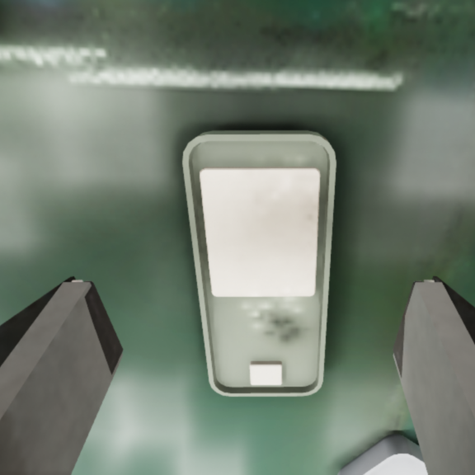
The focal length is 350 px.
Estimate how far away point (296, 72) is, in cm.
11.3
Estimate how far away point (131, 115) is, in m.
0.118
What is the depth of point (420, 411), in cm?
7.5
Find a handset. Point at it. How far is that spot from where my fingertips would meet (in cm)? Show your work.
Where the fingertips would meet: pixel (257, 296), depth ~ 9.3 cm
Handset: pixel (278, 345), depth ~ 14.8 cm
Ahead = object depth - fingertip depth = 14.8 - 9.3 = 5.5 cm
Right of the fingertips ~ 0.5 cm
Down from the fingertips ~ 3.1 cm
Straight-line distance = sqrt(ahead**2 + right**2 + down**2) = sqrt(5.5**2 + 0.5**2 + 3.1**2) = 6.3 cm
